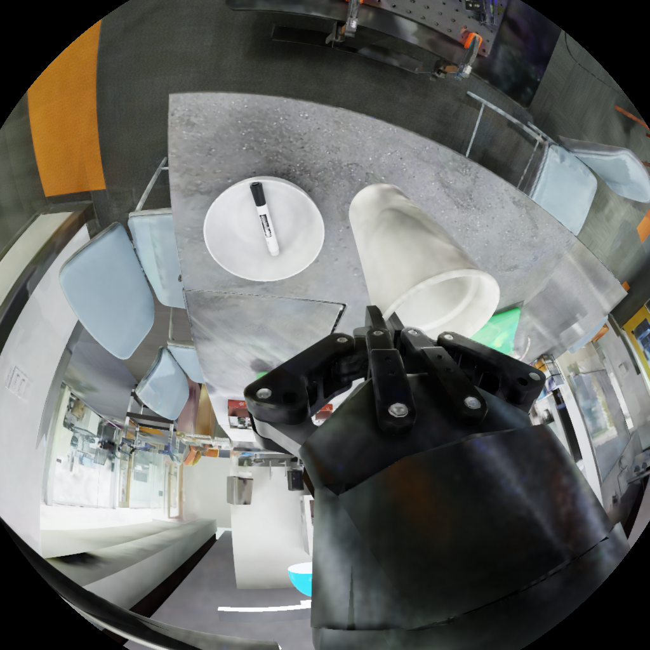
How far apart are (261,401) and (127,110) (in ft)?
5.135

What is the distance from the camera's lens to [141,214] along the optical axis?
644 millimetres

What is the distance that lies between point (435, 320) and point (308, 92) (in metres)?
1.244

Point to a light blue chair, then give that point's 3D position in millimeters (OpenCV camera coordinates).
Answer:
[560,185], at (964, -574, 648)

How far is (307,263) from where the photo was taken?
393 millimetres

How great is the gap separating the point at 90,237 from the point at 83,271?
1.058m

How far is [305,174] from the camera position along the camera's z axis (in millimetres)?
337

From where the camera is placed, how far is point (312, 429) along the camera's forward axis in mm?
83

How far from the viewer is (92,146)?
76.8 cm

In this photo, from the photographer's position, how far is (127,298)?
30.90 inches

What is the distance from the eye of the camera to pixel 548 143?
0.527 meters

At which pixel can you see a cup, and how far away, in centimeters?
(420,297), 21.4 centimeters

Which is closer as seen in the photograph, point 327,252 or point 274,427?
point 274,427

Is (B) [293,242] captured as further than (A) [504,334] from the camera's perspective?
No

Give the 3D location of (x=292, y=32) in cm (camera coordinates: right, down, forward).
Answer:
(-12.1, -108.6, 51.9)

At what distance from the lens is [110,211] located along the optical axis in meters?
1.117

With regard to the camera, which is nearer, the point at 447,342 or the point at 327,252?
the point at 447,342

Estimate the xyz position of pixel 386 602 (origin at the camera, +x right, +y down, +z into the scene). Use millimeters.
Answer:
(9, 41, 22)

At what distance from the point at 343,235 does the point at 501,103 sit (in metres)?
1.456
